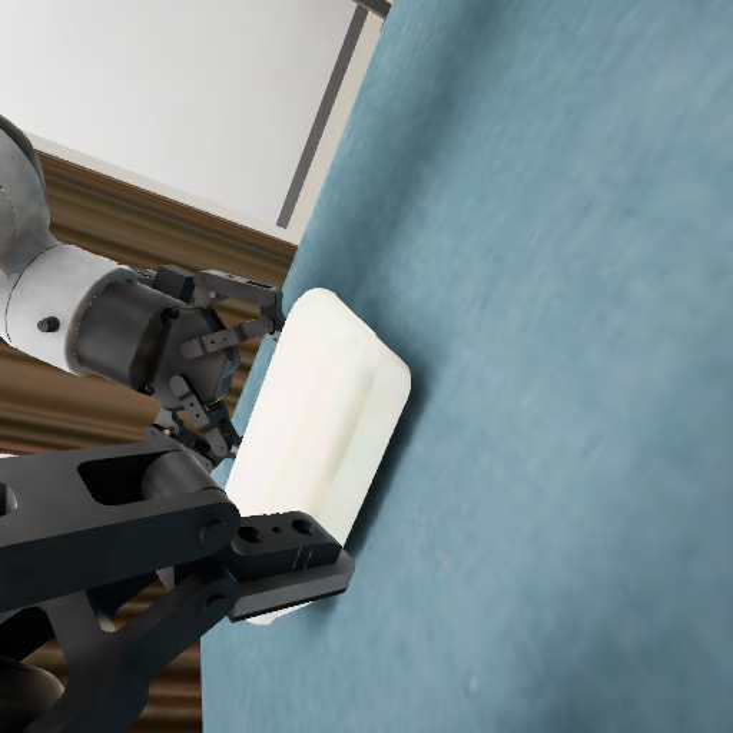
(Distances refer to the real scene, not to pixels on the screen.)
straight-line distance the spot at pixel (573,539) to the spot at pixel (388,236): 25 centimeters
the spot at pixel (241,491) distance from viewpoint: 35 centimeters
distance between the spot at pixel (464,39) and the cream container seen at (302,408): 26 centimeters
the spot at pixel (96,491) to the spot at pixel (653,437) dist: 15 centimeters
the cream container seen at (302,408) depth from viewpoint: 29 centimeters
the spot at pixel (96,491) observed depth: 11 centimeters
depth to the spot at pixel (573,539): 19 centimeters
